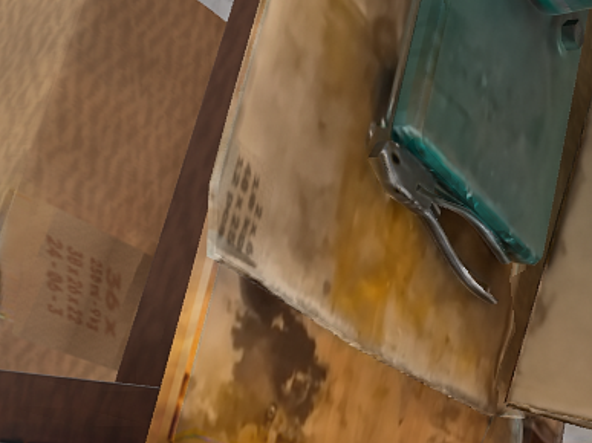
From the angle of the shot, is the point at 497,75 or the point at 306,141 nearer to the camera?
the point at 306,141

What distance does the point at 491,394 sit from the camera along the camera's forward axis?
0.882 metres

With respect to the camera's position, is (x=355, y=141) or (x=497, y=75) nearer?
(x=355, y=141)

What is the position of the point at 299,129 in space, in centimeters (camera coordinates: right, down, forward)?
(0.2, -5.7, 66.7)

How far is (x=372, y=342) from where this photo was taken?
73.4cm

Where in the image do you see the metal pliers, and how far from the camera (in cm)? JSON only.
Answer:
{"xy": [384, 159], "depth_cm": 71.9}

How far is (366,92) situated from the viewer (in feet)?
2.386

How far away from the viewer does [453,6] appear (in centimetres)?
76.9

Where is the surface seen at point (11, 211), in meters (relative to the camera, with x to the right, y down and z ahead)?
(-0.247, -0.008, 0.953)

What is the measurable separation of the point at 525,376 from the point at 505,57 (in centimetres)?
26.4

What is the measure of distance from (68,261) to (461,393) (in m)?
0.390

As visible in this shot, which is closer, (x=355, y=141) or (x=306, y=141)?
(x=306, y=141)

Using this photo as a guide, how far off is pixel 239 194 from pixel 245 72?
0.234 feet

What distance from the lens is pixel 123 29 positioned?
104.2 centimetres

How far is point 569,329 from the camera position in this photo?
892 millimetres

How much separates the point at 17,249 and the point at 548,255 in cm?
46.5

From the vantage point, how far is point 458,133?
0.776 metres

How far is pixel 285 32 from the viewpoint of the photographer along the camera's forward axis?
656 millimetres
